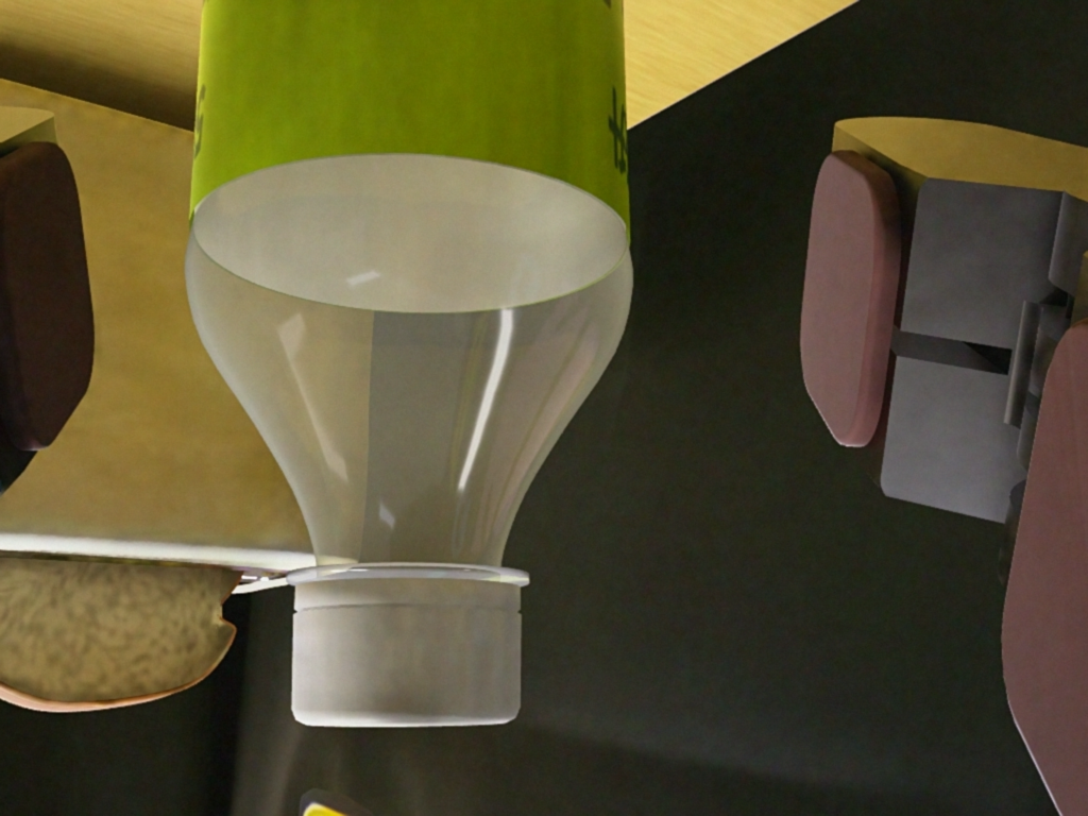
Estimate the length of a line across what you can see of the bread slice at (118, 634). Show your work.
True span: about 4.8 cm
Endpoints: (114, 707), (122, 564)
Span in the image = sqrt((122 - 114)^2 + (707 - 564)^2) = 143 px
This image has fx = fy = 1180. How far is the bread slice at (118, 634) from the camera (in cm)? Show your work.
Distance from the camera = focal length * true span / span in the image = 1180 * 4.8 / 143 = 39.6 cm
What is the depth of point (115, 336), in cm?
39.6
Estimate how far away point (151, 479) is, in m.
0.393
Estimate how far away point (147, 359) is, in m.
0.401
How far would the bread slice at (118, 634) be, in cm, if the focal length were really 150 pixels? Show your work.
Distance from the camera = focal length * true span / span in the image = 150 * 4.8 / 143 = 5.0 cm
